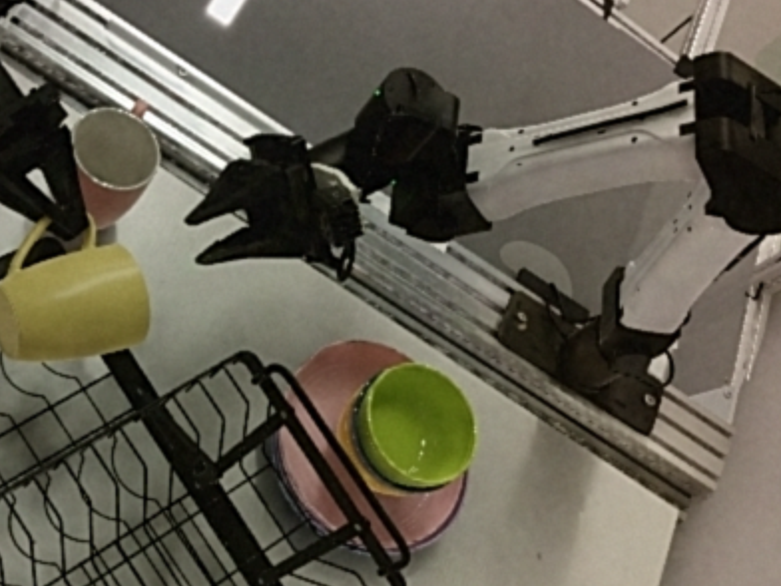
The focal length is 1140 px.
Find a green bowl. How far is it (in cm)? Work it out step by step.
Position in the image: (409, 447)
Endpoints: (372, 382), (461, 472)
Apparent size = √((461 − 372)² + (472 − 382)²) = 127 px
Actual size ≈ 11.2 cm
Depth = focal length × actual size ÷ apparent size = 1140 × 11.2 ÷ 127 = 100.5 cm
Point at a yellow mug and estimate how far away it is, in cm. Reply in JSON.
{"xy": [78, 311], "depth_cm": 83.1}
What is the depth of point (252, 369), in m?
0.810
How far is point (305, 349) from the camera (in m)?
1.121
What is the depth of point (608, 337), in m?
1.101
